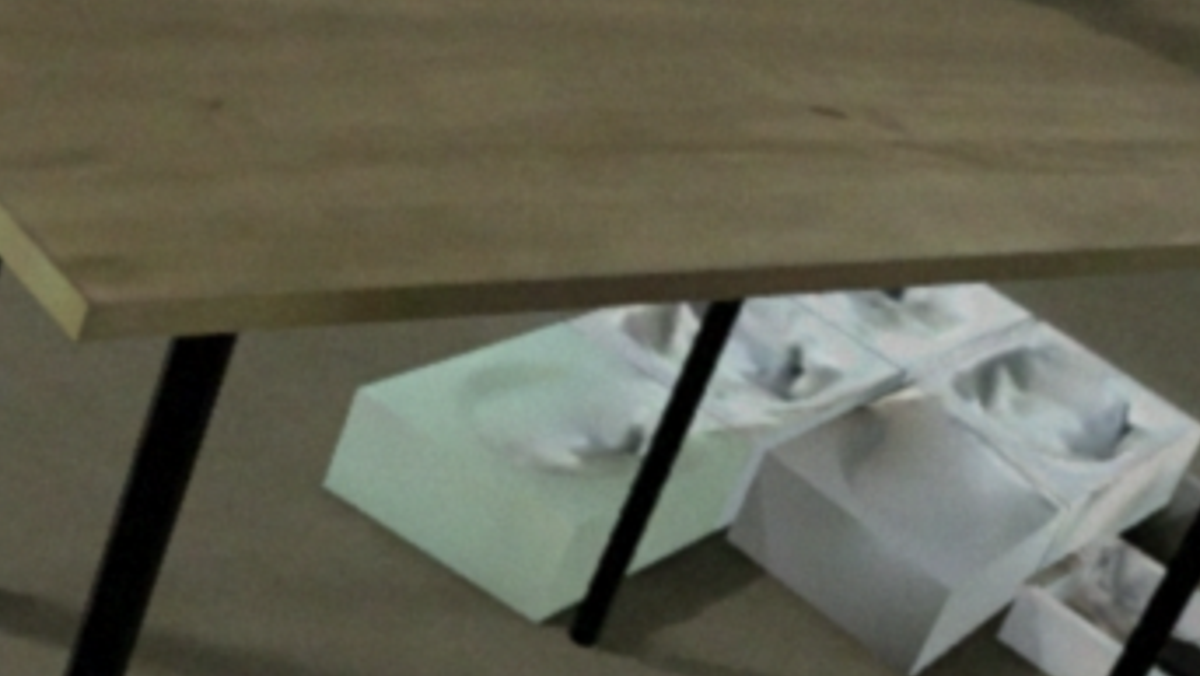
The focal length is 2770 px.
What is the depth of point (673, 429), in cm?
222.2
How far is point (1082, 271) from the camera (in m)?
1.447
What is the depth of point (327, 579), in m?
2.268
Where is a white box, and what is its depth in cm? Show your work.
Position in the image: (876, 551)
Endpoints: (790, 438), (1003, 605)
Size in the image = √((1003 − 790)² + (605 − 438)²) = 271 px
True size ≈ 26.2 cm
Depth = focal length × true size / size in the image = 2770 × 26.2 / 271 = 267.8 cm
